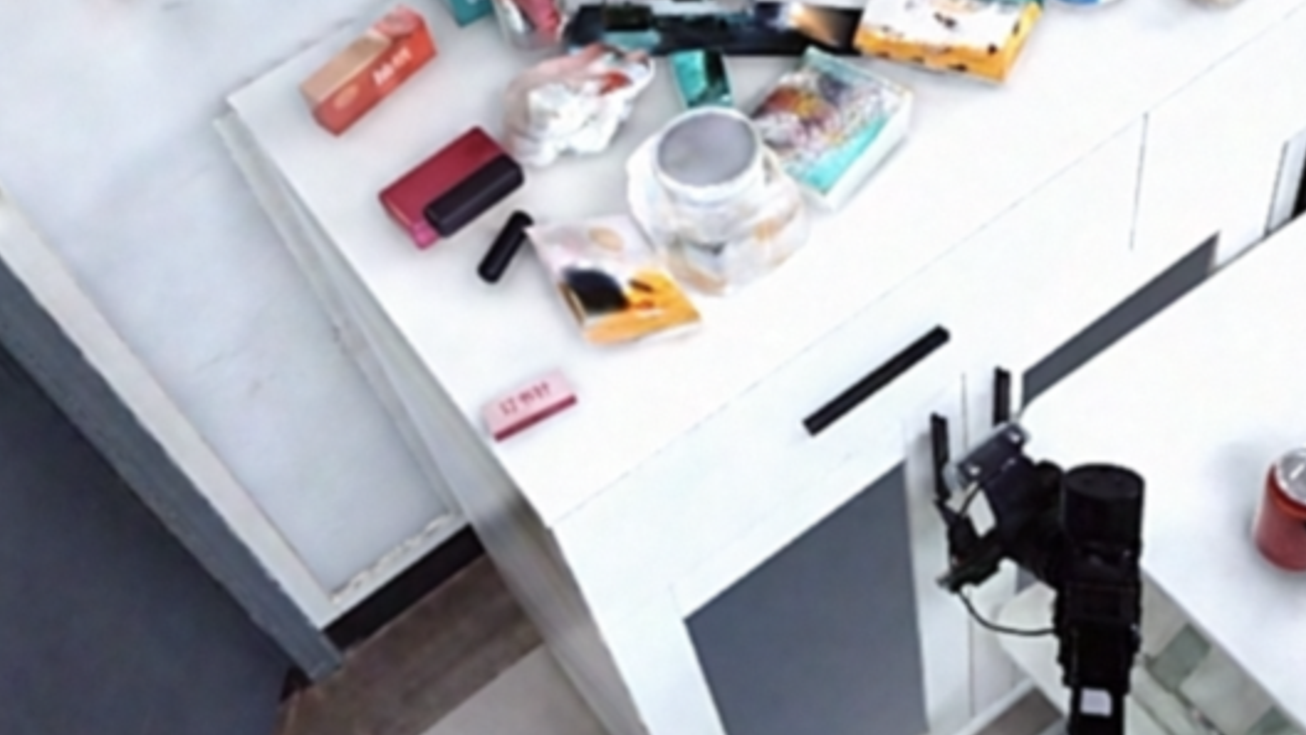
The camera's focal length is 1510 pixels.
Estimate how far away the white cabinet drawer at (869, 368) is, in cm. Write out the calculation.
Physical span ≈ 59.7 cm
Endpoints: (574, 580), (1137, 178)
Apparent span = √((1137 − 574)² + (580 − 178)²) = 692 px
Distance from the camera = focal length × physical span ÷ apparent span = 1510 × 59.7 ÷ 692 = 130.3 cm
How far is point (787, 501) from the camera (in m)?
1.33
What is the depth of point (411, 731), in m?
2.24
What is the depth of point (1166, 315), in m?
1.49
